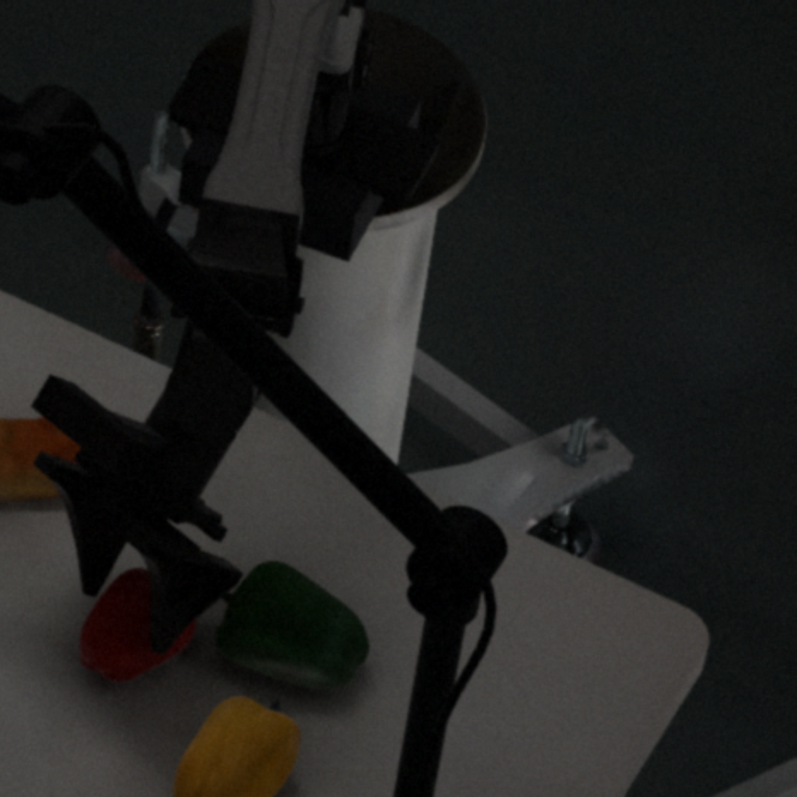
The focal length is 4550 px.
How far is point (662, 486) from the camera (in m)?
4.323
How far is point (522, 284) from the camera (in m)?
4.486
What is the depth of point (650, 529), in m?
4.286
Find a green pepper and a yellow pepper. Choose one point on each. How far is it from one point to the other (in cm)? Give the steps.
Green pepper: at (279, 637), depth: about 304.4 cm
Yellow pepper: at (247, 756), depth: about 296.7 cm
Gap in the image plane: about 7.8 cm
Depth gap = 304.4 - 296.7 = 7.7 cm
Total distance = sqrt(gap in the image plane^2 + depth gap^2) = sqrt(7.8^2 + 7.7^2) = 11.0 cm
